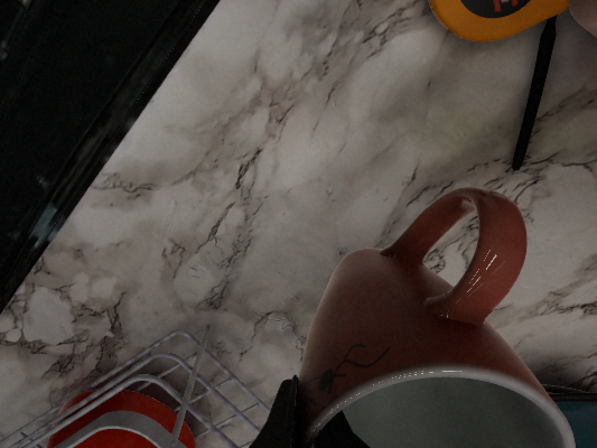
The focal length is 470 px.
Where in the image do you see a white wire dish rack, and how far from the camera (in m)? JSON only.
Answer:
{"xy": [119, 422], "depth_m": 0.229}

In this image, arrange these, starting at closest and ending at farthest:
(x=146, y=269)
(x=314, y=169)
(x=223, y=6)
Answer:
1. (x=223, y=6)
2. (x=314, y=169)
3. (x=146, y=269)

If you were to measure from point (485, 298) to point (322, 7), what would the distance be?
176 mm

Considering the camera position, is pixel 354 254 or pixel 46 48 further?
pixel 46 48

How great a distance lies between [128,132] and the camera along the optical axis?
0.284 meters

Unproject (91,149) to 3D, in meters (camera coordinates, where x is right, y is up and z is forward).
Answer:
(-0.135, 0.048, 0.305)

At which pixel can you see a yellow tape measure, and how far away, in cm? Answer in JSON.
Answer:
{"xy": [476, 14], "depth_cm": 21.8}

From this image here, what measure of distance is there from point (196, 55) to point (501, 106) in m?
0.170

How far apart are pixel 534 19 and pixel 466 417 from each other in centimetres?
18.0

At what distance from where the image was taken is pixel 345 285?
0.600ft

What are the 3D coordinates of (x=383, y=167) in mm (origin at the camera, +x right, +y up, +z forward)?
(50, 34, 277)

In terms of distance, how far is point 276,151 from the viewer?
280 millimetres

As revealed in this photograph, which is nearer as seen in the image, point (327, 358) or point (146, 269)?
point (327, 358)

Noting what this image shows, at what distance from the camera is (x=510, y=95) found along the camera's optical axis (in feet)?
0.827

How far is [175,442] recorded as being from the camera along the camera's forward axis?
0.781 ft

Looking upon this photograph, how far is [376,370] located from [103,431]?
0.265 metres

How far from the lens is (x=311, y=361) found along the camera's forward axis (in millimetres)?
155

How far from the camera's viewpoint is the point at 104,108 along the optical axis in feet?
0.925

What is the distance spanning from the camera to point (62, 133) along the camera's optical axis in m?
0.286
